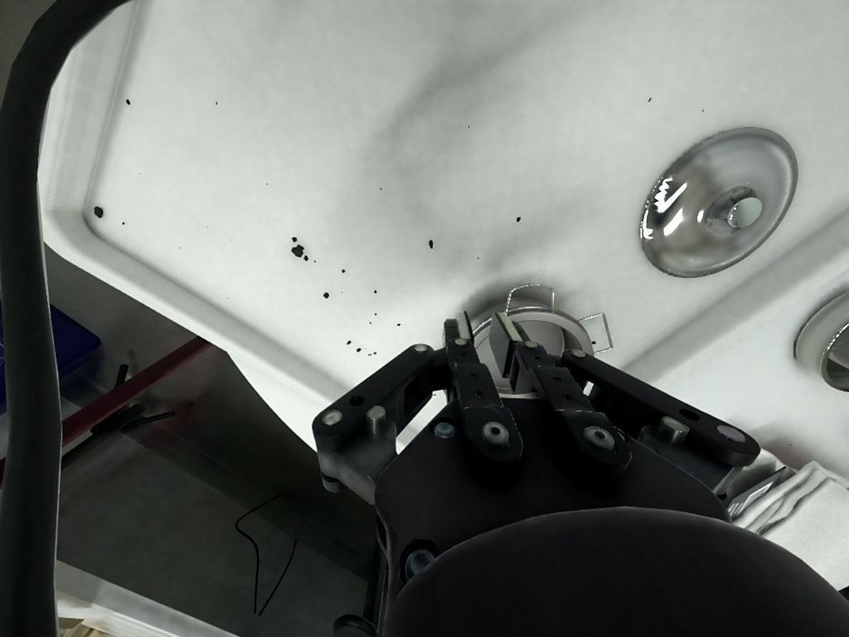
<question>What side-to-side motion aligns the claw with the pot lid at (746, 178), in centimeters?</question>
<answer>That's 16.9 centimeters to the right.</answer>
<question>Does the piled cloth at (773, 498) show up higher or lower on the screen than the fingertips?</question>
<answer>In the image, the piled cloth at (773, 498) appears lower than the fingertips.</answer>
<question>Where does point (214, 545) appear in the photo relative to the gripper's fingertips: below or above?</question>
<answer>In the photo, point (214, 545) is below the gripper's fingertips.</answer>
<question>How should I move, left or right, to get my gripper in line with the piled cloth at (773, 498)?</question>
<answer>My answer: right.</answer>
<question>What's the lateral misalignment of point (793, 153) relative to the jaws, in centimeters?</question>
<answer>20.0 centimeters to the right, roughly.</answer>
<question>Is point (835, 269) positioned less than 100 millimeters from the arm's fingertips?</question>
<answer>no</answer>
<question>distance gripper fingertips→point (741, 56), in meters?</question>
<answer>The fingertips are 0.216 meters from point (741, 56).</answer>
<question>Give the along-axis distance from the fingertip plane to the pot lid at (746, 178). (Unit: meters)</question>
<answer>Approximately 0.047 meters.</answer>
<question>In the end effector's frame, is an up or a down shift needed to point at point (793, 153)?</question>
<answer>You'd move up.</answer>
